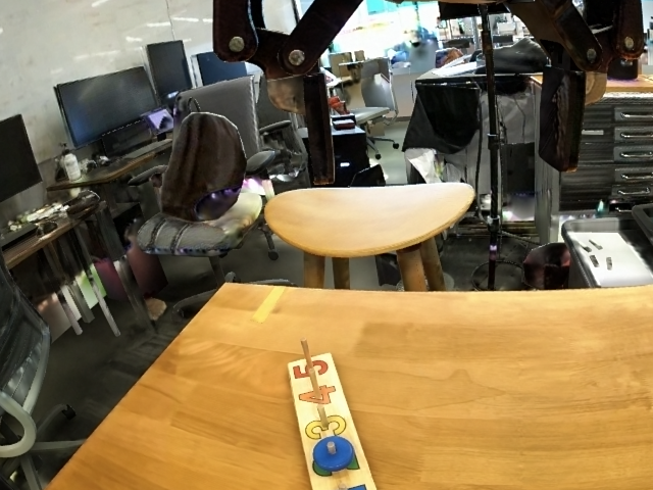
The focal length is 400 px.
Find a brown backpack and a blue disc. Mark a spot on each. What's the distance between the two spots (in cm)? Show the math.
Brown backpack: at (198, 154), depth ≈ 144.5 cm
Blue disc: at (342, 451), depth ≈ 31.7 cm
Offset across the image ≈ 66.2 cm
Depth offset = 144.5 - 31.7 = 112.8 cm
Straight-line distance = sqrt(offset across the image^2 + depth offset^2) = sqrt(66.2^2 + 112.8^2) = 130.8 cm
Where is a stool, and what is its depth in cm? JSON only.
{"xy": [401, 230], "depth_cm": 67.3}
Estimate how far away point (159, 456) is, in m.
0.35
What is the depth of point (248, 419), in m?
0.39
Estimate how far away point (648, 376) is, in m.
0.31
